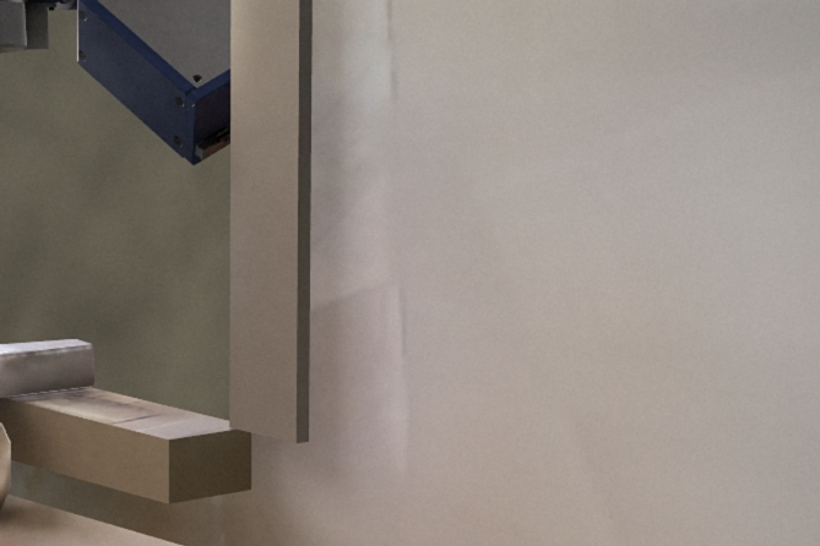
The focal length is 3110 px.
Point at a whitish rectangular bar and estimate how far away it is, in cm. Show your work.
Position in the image: (72, 356)
Opposite edges: (44, 341), (48, 391)
Size in the image = sqrt((48 - 44)^2 + (391 - 341)^2) = 50 px
Actual size ≈ 2.4 cm
Distance = focal length * actual size / size in the image = 3110 * 2.4 / 50 = 149.3 cm
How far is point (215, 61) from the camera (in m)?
1.40
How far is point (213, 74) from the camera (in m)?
1.39
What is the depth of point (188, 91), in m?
1.38
